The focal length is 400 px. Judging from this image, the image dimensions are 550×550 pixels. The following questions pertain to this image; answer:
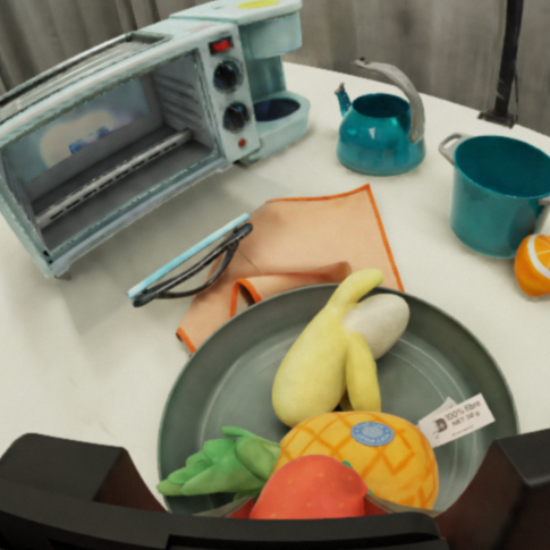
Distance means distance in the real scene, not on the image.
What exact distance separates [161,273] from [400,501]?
0.849 ft

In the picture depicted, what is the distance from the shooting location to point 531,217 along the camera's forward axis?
312 mm

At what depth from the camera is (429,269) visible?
0.369 m

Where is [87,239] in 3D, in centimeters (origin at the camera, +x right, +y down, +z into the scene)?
(-21.5, -3.8, 42.5)

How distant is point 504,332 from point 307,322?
17.3cm

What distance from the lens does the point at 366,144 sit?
0.456m

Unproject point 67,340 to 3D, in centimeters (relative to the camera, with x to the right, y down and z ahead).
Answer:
(-22.3, 7.1, 38.8)

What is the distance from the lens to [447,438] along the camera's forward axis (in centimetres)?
21.6

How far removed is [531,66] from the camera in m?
0.536

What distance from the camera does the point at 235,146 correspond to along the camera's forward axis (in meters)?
0.490

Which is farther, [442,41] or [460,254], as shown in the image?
[442,41]

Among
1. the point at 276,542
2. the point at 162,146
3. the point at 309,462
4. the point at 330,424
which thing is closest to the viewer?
the point at 276,542

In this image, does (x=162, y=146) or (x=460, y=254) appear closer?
(x=460, y=254)

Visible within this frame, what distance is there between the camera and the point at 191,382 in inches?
11.90

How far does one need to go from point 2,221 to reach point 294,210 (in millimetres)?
525

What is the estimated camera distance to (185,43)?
37.0 cm

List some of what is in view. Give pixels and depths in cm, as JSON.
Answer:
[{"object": "yellow stuffed banana", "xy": [358, 330], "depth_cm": 26.5}, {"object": "light blue toaster oven", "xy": [120, 180], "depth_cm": 48.9}, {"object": "teal kettle", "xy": [398, 125], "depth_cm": 44.1}, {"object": "teal pot", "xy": [492, 218], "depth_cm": 32.6}]

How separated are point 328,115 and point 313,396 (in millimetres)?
503
